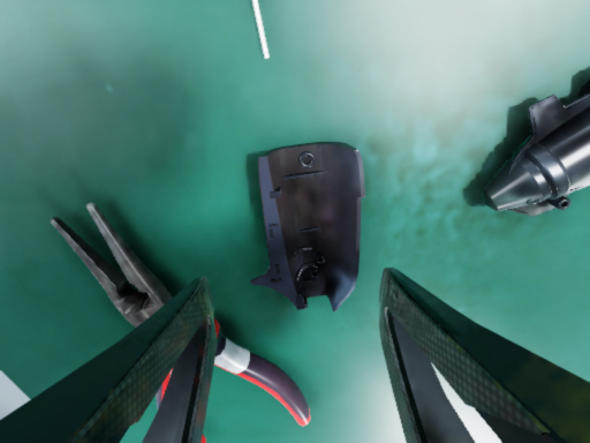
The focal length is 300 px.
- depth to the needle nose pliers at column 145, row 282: 4.9 inches.
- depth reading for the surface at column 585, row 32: 3.9 inches.
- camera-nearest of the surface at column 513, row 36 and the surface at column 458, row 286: The surface at column 513, row 36.
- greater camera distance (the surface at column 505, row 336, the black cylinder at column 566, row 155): The surface at column 505, row 336.
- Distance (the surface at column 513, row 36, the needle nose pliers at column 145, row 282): 6.3 inches.
